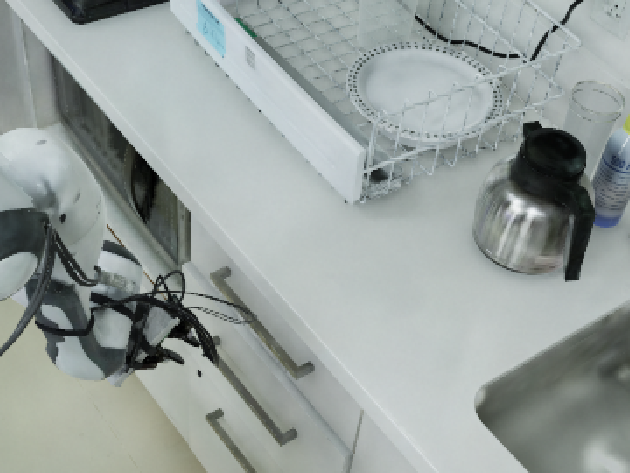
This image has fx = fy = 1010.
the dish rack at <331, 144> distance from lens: 5 ft
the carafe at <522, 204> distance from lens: 5 ft
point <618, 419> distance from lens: 5 ft
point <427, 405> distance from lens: 4 ft
